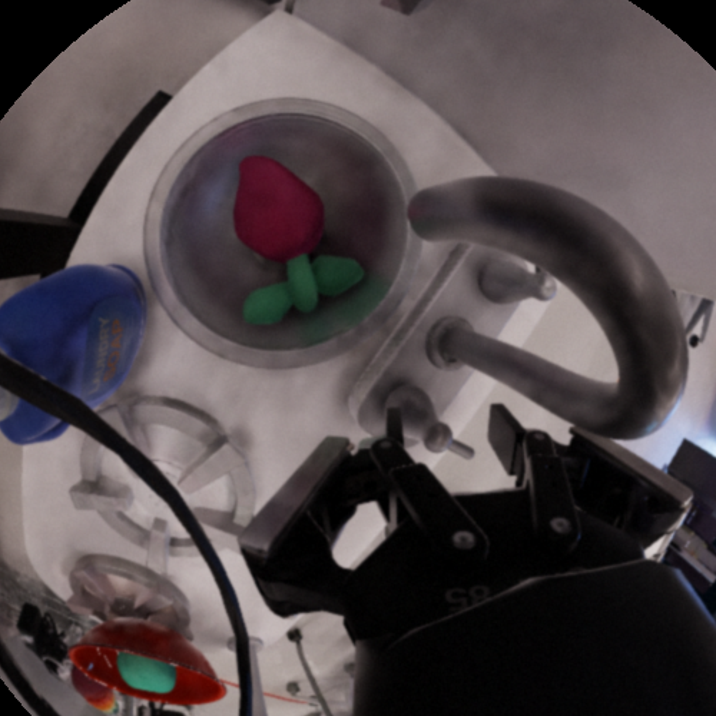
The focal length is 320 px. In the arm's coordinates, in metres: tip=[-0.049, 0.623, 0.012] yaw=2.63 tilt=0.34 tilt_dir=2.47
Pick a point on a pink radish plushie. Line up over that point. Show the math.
Pink radish plushie: at (282, 198)
Where the gripper would land: (434, 410)
Offset right in the image ≈ -0.066 m
Offset up in the image ≈ 0.124 m
Image right, in the arm's axes = (cos(yaw), sin(yaw)) = (cos(2.63), sin(2.63)) = (-0.872, 0.490)
Image up, in the arm's axes = (-sin(yaw), cos(yaw)) = (-0.490, -0.872)
Move = offset right × image right + offset up × image up = -0.066 × (-0.872, 0.490) + 0.124 × (-0.490, -0.872) = (-0.003, -0.140) m
Goal = tip + move = (-0.049, 0.623) + (-0.003, -0.140) = (-0.052, 0.483) m
Distance to move = √((-0.003)² + (-0.140)²) = 0.140 m
Lined up already (within 0.02 m)? 0.140 ≥ 0.02, so no
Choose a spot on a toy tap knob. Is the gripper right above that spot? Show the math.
Toy tap knob: at (514, 287)
Where the gripper would land: (434, 410)
Offset right in the image ≈ 0.050 m
Offset up in the image ≈ 0.068 m
Image right, in the arm's axes = (cos(yaw), sin(yaw)) = (cos(2.63), sin(2.63)) = (-0.872, 0.490)
Image up, in the arm's axes = (-sin(yaw), cos(yaw)) = (-0.490, -0.872)
Move = offset right × image right + offset up × image up = 0.050 × (-0.872, 0.490) + 0.068 × (-0.490, -0.872) = (-0.077, -0.035) m
Goal = tip + move = (-0.049, 0.623) + (-0.077, -0.035) = (-0.126, 0.588) m
Distance to move = √((-0.077)² + (-0.035)²) = 0.085 m
Lined up (within 0.02 m)? 0.085 ≥ 0.02, so no
